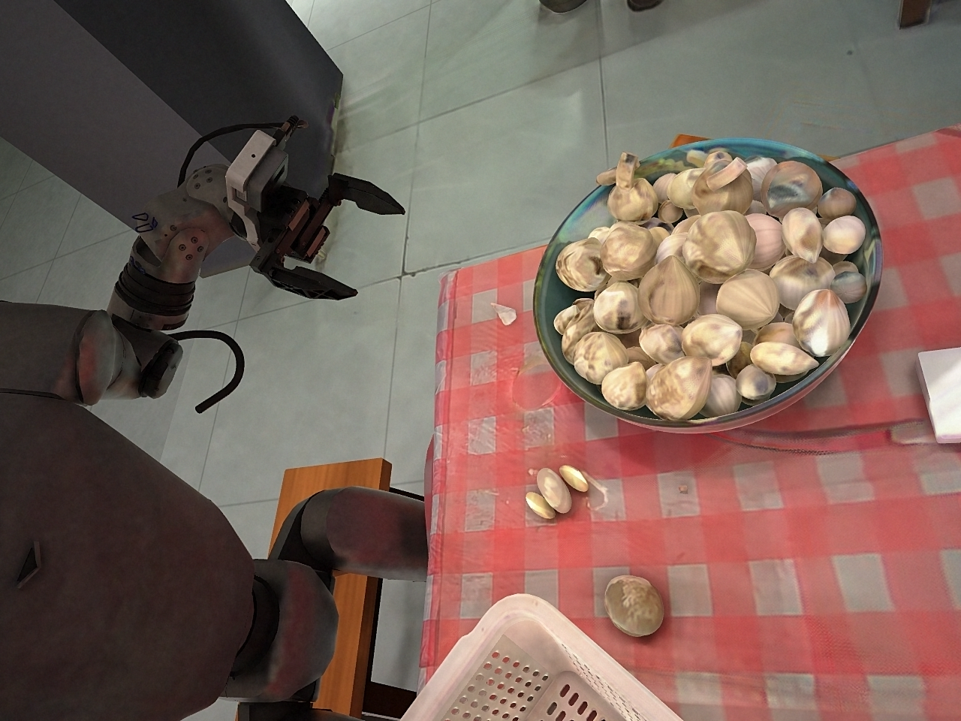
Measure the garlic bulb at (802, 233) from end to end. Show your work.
Actual size ~ 3.2 cm
Edge pixels: (793, 254), (812, 212)
Size in the image = sqrt((812 - 793)**2 + (254 - 212)**2) = 46 px
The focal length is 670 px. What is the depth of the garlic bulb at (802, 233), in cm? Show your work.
Distance from the camera = focal length * actual size / size in the image = 670 * 3.2 / 46 = 46.6 cm
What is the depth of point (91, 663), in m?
0.41
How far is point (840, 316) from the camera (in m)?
0.43
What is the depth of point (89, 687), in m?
0.42
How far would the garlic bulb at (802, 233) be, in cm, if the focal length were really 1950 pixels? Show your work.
Distance from the camera = focal length * actual size / size in the image = 1950 * 3.2 / 46 = 135.7 cm
